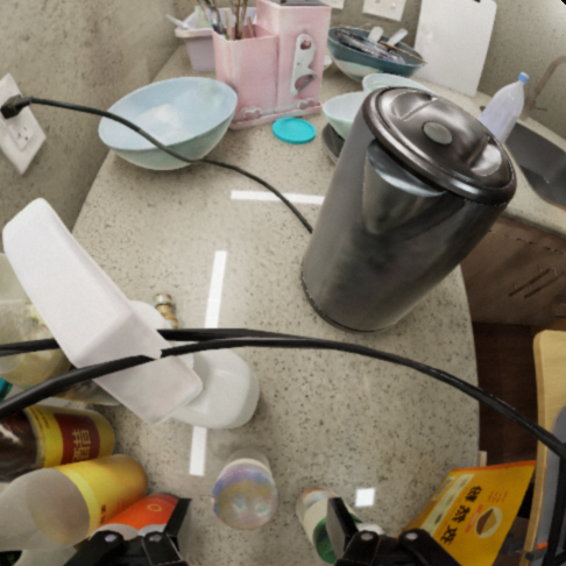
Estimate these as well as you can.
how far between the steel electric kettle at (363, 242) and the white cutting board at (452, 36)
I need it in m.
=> Around 0.926 meters
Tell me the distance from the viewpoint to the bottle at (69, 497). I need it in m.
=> Around 0.121 meters
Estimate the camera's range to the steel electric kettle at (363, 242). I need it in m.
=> Around 0.216 meters
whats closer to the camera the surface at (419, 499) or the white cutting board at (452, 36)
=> The surface at (419, 499)
